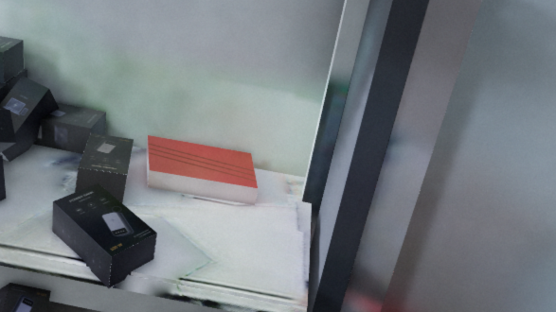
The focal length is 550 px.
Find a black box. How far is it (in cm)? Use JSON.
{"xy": [121, 247], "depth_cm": 93.6}
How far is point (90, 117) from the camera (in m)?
1.333
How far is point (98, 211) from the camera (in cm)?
100.6
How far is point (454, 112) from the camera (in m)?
0.847
